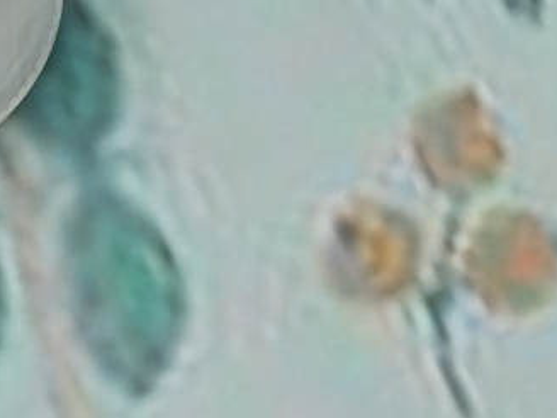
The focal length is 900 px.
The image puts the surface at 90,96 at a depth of 0.17 m.
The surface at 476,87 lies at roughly 0.19 m from the camera.
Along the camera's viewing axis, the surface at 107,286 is 0.16 m out.
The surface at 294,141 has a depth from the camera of 0.17 m.
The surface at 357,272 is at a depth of 0.17 m.
